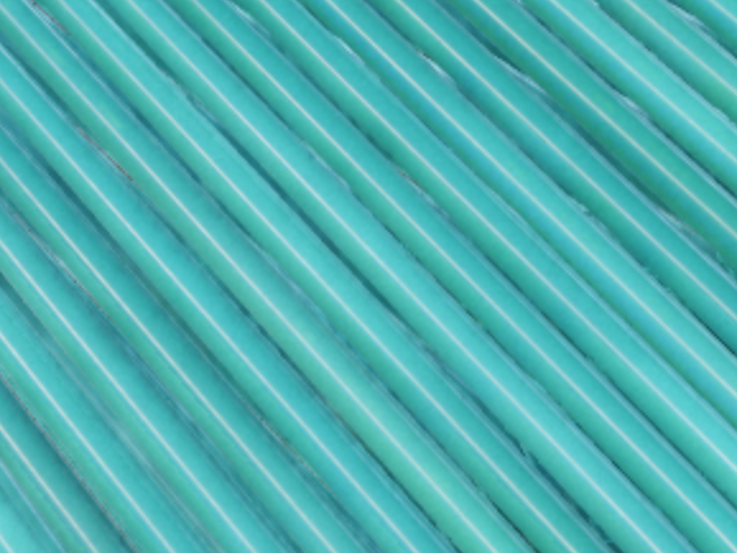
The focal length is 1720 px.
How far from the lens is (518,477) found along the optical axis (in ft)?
0.852

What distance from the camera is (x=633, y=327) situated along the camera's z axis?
272 mm

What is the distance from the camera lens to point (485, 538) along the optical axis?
0.256 meters

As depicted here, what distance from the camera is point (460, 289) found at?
275mm

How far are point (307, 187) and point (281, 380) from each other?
1.35 inches

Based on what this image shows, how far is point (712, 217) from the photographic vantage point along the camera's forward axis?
0.274 meters

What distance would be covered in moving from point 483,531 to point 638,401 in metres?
0.031

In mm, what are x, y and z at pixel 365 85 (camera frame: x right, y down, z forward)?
(0, -32, 292)

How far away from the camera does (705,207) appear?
27.5 centimetres

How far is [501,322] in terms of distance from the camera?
0.271 m

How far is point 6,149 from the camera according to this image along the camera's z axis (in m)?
0.295

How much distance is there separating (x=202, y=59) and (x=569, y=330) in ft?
0.262

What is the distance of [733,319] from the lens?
0.267 meters

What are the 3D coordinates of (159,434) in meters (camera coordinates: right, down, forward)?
(-0.033, 0.025, 0.269)

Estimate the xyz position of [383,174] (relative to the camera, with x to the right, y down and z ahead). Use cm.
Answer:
(0.3, -1.7, 28.4)
